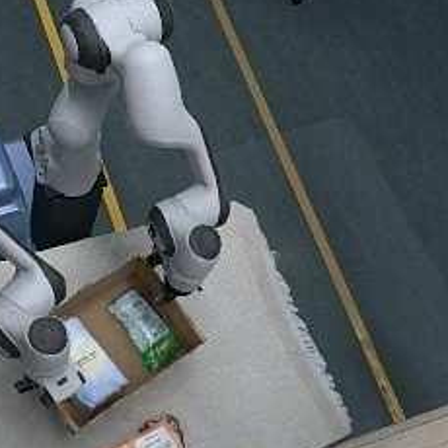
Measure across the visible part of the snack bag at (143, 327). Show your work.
True size ≈ 20.1 cm
Edge pixels: (120, 294), (167, 361)
Size in the image = √((167 − 120)² + (361 − 294)²) = 82 px
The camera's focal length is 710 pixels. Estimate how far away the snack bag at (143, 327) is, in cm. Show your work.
Distance from the camera = focal length × true size ÷ size in the image = 710 × 20.1 ÷ 82 = 174.0 cm
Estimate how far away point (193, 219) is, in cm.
144.4
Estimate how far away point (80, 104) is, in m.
1.543
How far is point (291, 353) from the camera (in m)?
1.901
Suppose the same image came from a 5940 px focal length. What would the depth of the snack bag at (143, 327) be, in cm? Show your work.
Distance from the camera = focal length × true size ÷ size in the image = 5940 × 20.1 ÷ 82 = 1456.0 cm
